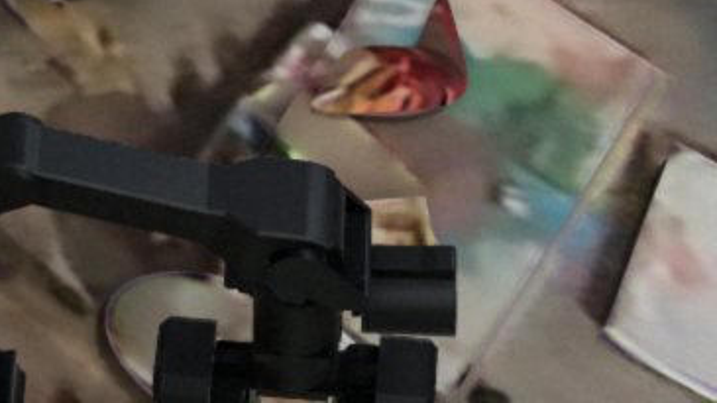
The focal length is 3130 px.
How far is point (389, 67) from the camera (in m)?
2.627
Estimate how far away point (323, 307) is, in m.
1.995
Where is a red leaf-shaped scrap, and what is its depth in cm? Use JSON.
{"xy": [437, 81], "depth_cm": 263.3}
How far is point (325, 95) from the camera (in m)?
2.608
